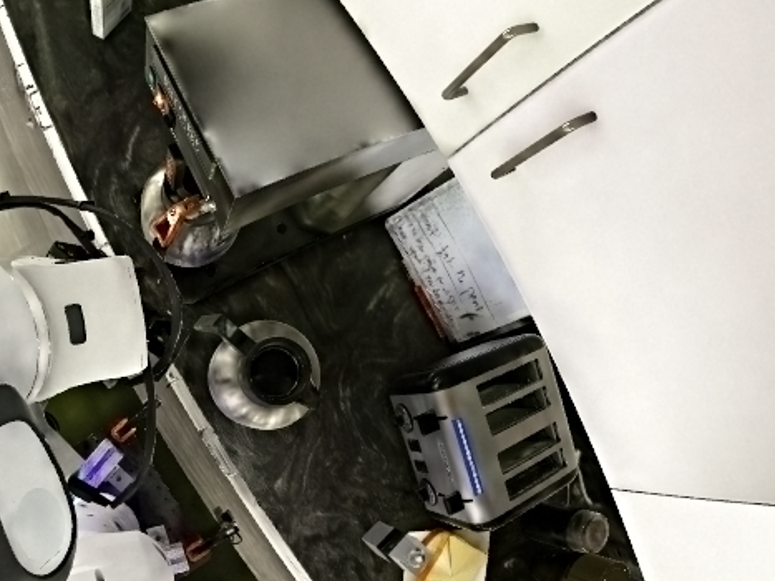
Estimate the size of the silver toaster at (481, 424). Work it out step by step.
Actual size ≈ 28.4 cm
Edges: (458, 353), (512, 519)
Size in pixels = sqrt((512 - 458)^2 + (519 - 353)^2) = 175 px
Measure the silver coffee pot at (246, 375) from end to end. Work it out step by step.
Actual size ≈ 16.8 cm
Edges: (207, 380), (316, 354)
Size in pixels = sqrt((316 - 207)^2 + (380 - 354)^2) = 112 px
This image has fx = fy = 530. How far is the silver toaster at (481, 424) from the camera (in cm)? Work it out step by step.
Distance from the camera = focal length * actual size / size in pixels = 530 * 28.4 / 175 = 86.0 cm
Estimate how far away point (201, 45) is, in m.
0.428
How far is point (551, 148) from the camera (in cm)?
37.8
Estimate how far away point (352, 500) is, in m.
0.894
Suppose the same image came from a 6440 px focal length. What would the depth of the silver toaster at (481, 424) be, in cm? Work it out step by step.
Distance from the camera = focal length * actual size / size in pixels = 6440 * 28.4 / 175 = 1045.1 cm
